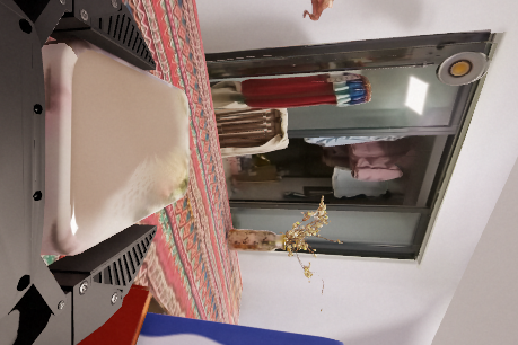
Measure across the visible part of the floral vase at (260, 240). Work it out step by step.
Physical size ≈ 18.7 cm
Endpoints: (228, 240), (285, 240)
Size in pixels = 285 - 228 = 57 px
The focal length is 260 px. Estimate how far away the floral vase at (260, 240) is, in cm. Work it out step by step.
Depth = focal length · physical size / size in pixels = 260 · 18.7 / 57 = 85.3 cm
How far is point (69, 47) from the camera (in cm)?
11.6
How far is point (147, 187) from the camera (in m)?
0.178
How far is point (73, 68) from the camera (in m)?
0.117
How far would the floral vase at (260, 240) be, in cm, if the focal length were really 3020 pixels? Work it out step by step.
Depth = focal length · physical size / size in pixels = 3020 · 18.7 / 57 = 990.8 cm
